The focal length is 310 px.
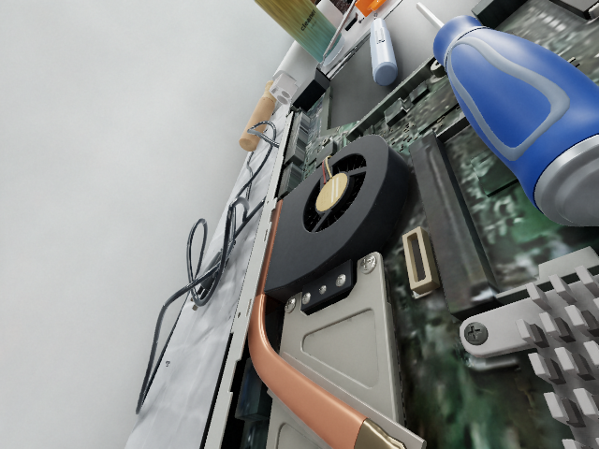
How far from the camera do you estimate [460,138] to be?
9.8 cm

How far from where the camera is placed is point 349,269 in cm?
9.5

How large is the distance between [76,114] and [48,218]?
0.140 m

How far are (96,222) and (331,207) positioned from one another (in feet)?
1.041

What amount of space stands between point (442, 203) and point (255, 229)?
0.586ft

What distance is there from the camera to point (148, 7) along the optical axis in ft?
1.707

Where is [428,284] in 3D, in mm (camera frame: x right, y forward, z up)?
(32, 77, -15)

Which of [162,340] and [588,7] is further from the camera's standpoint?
[162,340]

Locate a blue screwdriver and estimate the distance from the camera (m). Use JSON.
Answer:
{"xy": [555, 118], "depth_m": 0.051}

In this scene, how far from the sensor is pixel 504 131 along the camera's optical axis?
0.062 meters

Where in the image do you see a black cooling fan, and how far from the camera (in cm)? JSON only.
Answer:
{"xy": [310, 250], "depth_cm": 11.2}

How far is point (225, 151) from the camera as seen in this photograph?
0.493 metres

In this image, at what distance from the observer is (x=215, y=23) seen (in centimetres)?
62.3

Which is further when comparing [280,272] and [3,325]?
[3,325]

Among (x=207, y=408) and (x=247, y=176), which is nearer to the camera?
(x=207, y=408)

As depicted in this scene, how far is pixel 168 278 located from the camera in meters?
0.355

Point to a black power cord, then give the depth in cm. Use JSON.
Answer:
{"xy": [210, 271], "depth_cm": 19.3}

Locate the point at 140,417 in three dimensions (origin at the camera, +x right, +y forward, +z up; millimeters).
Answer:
(-122, 237, -149)

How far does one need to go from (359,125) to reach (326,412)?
0.409 feet

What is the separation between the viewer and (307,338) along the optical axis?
0.325 ft
